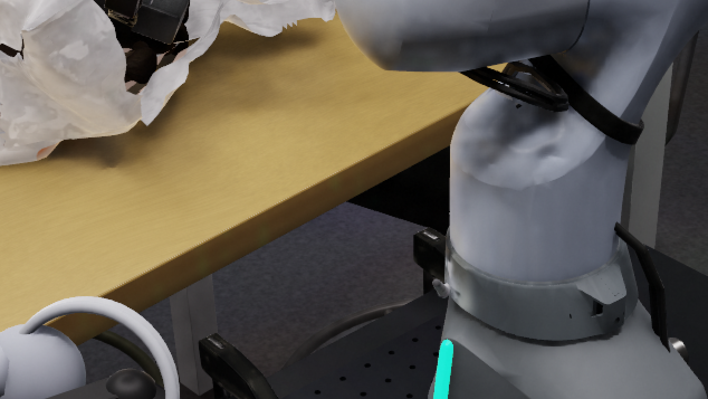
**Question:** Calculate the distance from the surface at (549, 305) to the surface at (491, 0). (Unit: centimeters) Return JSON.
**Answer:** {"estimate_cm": 21.5}

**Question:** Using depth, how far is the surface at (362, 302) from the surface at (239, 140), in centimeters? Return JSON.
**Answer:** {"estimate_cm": 149.1}

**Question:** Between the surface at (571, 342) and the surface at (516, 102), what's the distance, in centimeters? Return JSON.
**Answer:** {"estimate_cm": 15.6}

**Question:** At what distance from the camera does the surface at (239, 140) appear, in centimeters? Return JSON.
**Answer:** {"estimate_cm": 116.9}

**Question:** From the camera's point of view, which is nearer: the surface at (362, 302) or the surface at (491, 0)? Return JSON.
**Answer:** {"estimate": "surface at (491, 0)"}

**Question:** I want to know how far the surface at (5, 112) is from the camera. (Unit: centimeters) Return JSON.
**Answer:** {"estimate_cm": 112.4}

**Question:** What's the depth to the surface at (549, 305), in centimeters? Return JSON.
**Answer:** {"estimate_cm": 87.4}

